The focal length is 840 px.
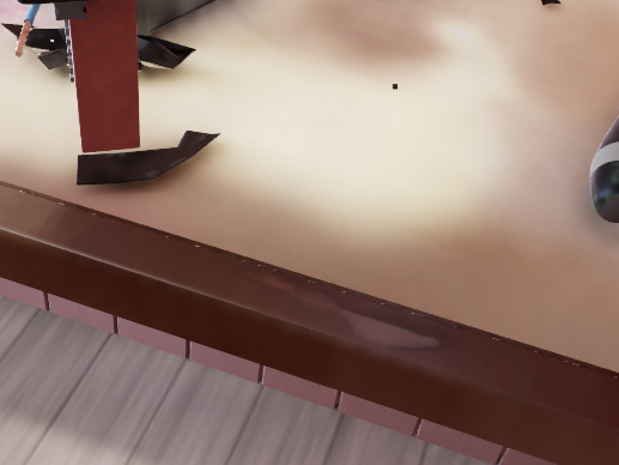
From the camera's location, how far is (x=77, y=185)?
300 mm

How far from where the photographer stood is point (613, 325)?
284 mm

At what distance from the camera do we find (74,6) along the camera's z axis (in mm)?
186

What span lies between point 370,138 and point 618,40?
0.156 m

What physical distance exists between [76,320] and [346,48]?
0.945m

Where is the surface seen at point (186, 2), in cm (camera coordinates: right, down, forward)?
(-5.7, -10.7, 38.6)

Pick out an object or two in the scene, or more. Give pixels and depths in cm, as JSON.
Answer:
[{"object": "black tape strip", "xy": [125, 167], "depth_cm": 30.8}]

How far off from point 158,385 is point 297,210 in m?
0.920

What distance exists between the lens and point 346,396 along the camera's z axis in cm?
114.6

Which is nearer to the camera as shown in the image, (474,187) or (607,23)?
(474,187)

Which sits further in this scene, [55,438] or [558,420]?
[55,438]

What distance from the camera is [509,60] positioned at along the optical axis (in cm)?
39.3

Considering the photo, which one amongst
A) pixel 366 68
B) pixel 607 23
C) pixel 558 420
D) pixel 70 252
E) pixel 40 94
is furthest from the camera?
pixel 607 23

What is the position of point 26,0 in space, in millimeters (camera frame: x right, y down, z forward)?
(-62, -51, 180)

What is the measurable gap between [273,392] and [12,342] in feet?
1.269

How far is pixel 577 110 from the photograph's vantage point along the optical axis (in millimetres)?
369

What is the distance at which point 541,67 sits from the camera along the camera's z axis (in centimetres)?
39.1

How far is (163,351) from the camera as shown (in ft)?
3.987
